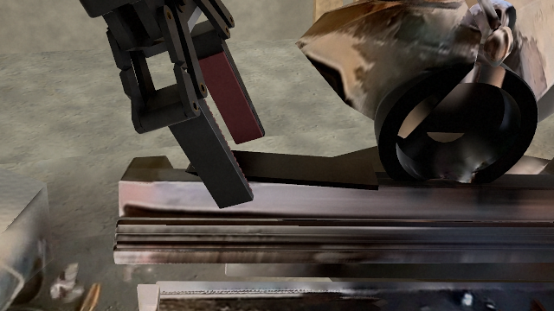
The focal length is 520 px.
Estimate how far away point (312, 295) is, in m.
0.34
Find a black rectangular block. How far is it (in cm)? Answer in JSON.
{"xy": [323, 168], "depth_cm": 34.4}
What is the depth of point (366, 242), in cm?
31.9
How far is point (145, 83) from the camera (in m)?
0.28
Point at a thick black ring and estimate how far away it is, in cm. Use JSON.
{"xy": [489, 107], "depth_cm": 33.4}
